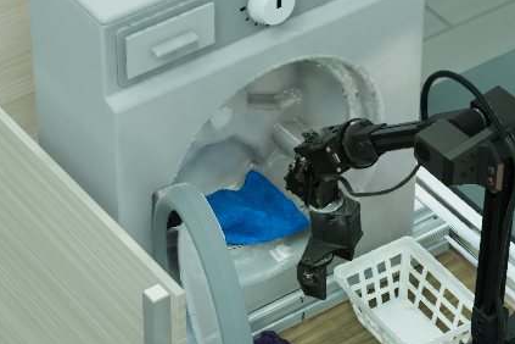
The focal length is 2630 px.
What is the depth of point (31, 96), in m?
2.96
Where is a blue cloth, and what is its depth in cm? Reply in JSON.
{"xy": [245, 205], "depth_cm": 275.4}
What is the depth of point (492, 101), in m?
2.34
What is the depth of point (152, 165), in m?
2.56
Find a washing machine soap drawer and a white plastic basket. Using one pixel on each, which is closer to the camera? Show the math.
Washing machine soap drawer: at (156, 49), depth ≈ 249.1 cm
White plastic basket: at (386, 318), depth ≈ 281.7 cm
Compare the depths: 249.1 < 281.7
Closer: washing machine soap drawer
